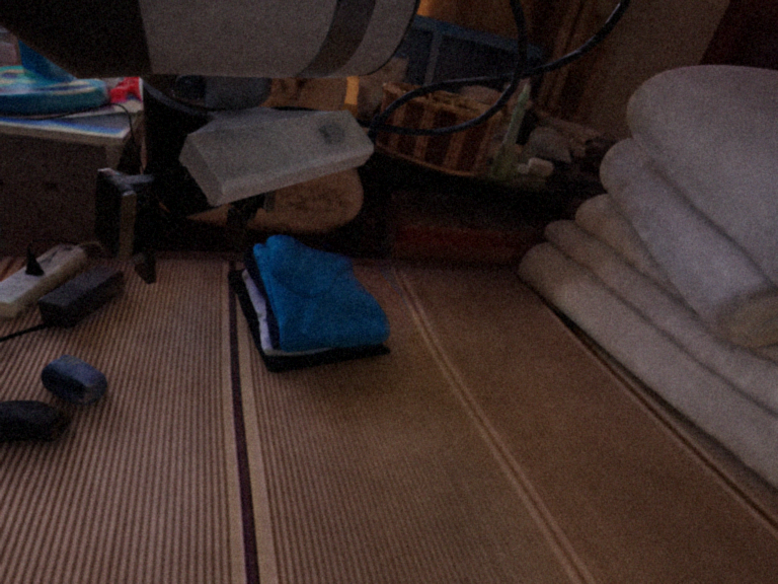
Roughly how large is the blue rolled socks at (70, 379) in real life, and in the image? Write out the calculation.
Physical size: about 8.3 cm
Opposite edges: (48, 364), (99, 398)
Apparent size = sqrt((99 - 48)^2 + (398 - 364)^2) = 61 px
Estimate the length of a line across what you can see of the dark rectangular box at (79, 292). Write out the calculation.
Physical size: about 6.7 cm
Opposite edges: (72, 279), (92, 313)
Apparent size = sqrt((92 - 72)^2 + (313 - 279)^2) = 39 px
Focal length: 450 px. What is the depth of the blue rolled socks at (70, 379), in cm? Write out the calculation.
Depth = focal length * physical size / apparent size = 450 * 8.3 / 61 = 61.2 cm
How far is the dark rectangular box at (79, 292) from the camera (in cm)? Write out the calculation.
Depth = focal length * physical size / apparent size = 450 * 6.7 / 39 = 77.3 cm
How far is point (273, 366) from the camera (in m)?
0.752
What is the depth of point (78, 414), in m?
0.616
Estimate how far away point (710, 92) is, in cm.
92.8
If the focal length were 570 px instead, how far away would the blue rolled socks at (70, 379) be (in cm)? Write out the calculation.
Depth = focal length * physical size / apparent size = 570 * 8.3 / 61 = 77.6 cm
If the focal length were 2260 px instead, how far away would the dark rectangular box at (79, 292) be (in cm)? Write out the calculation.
Depth = focal length * physical size / apparent size = 2260 * 6.7 / 39 = 388.3 cm
